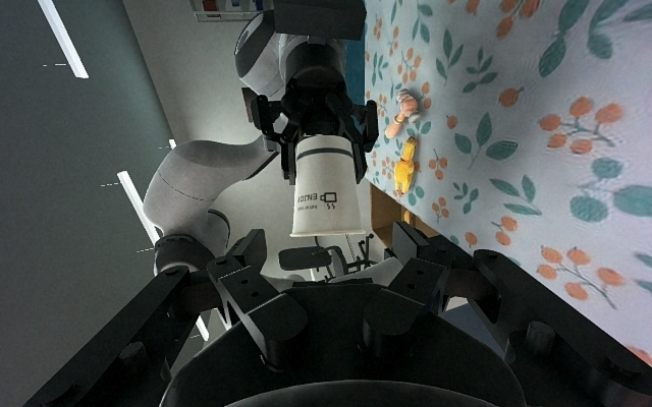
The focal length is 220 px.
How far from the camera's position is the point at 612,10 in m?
0.20

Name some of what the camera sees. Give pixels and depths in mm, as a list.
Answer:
- yellow rubber chicken (406, 171): 516 mm
- light orange toy hammer (410, 108): 462 mm
- white paper cup (323, 175): 180 mm

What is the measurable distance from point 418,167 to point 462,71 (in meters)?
0.20

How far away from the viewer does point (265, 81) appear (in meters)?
0.35

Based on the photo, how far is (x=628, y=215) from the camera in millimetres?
219

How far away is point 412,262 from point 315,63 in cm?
23.4

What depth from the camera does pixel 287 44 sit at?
25.7cm

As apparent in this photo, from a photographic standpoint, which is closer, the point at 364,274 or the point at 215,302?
the point at 215,302

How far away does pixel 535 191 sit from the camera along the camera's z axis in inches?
11.53

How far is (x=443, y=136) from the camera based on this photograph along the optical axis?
42.4cm

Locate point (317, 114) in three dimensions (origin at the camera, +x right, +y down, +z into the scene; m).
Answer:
(-0.009, -0.097, 0.237)

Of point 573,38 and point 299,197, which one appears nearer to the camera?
point 299,197

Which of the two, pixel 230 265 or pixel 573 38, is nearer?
pixel 230 265

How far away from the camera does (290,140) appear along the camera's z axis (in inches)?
8.52

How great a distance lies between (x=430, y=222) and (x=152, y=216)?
0.57 m

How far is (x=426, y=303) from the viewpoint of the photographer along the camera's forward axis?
0.06 metres

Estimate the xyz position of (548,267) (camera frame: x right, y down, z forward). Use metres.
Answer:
(0.301, 0.086, 0.295)

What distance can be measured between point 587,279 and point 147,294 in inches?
16.52
